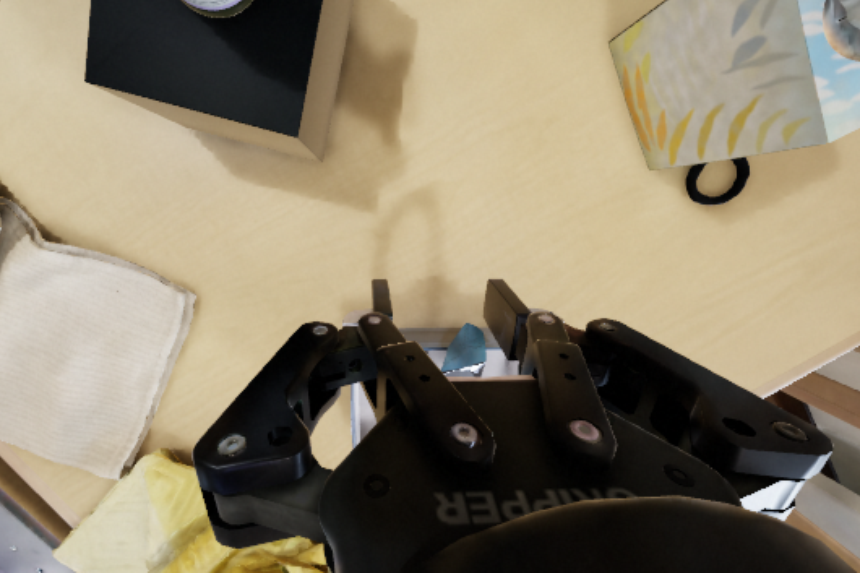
* **jaw tip to the beige cloth at (x=4, y=369) distance:** 42 cm
* **offset to the black box at (x=283, y=56), gripper frame:** Left 8 cm, up 11 cm and forward 8 cm
* **left or right from the gripper to the black ring at (x=705, y=198):** Right
* **side offset from the gripper to the spot at pixel (x=586, y=267):** Right 18 cm
* **L/R of the spot at pixel (x=304, y=551) w.r.t. gripper:** Left
* **the spot at pixel (x=810, y=163) offset from gripper (L/R):** Right 38 cm
* **the black ring at (x=705, y=198) range from camera:** 32 cm
* **forward reach from the gripper tips to the spot at pixel (x=586, y=267):** 15 cm
